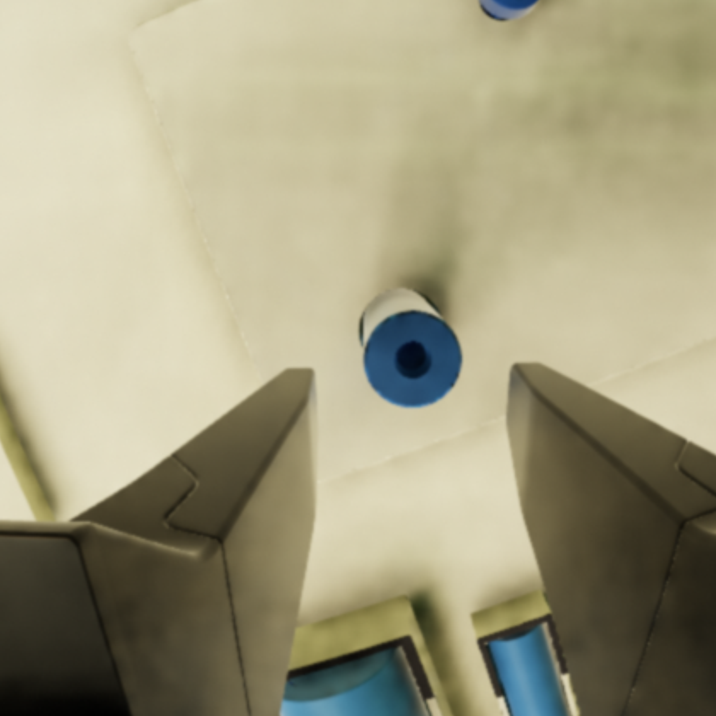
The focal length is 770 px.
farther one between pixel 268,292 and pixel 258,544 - Pixel 268,292
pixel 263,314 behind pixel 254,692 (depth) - 8.8 centimetres
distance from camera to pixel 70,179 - 16.6 centimetres
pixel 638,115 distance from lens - 15.0 centimetres
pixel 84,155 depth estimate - 16.5 centimetres
